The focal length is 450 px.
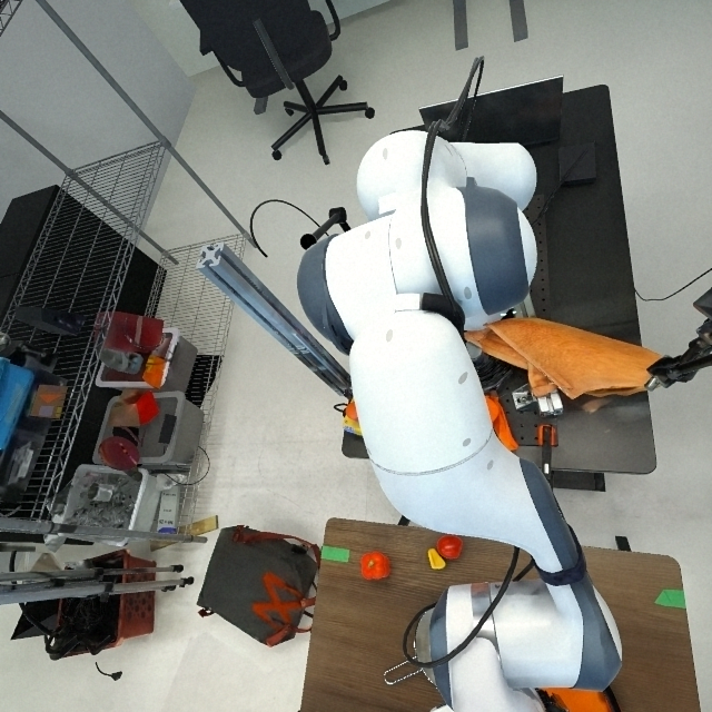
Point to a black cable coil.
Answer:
[500, 368]

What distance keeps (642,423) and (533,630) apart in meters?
0.535

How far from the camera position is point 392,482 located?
363mm

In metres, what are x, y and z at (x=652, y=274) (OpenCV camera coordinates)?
(1.074, -0.296, 1.614)

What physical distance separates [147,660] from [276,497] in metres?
0.771

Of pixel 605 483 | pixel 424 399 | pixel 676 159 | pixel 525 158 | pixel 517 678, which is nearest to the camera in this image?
pixel 424 399

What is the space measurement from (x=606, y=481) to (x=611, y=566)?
757 millimetres

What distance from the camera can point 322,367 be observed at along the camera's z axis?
906 millimetres

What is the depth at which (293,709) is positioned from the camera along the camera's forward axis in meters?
1.465

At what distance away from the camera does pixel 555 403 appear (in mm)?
827

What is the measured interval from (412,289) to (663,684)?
2.452 feet

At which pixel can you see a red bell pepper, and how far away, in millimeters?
[379,565], 823 millimeters

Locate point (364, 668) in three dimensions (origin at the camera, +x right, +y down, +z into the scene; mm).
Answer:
(15, 571, 815)

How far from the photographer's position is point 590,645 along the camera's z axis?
0.408 metres

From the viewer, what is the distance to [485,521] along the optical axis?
36.3cm

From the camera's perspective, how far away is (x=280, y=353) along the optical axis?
2073 mm

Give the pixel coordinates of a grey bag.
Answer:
[269,607]

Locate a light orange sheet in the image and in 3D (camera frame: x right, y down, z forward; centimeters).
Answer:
(601,373), at (43.7, 3.1, 79.5)

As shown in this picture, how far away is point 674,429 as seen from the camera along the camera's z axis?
1398mm

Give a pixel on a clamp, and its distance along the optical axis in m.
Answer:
[543,436], 0.823 m

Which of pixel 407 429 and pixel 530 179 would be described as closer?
pixel 407 429

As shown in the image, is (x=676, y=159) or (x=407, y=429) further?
(x=676, y=159)
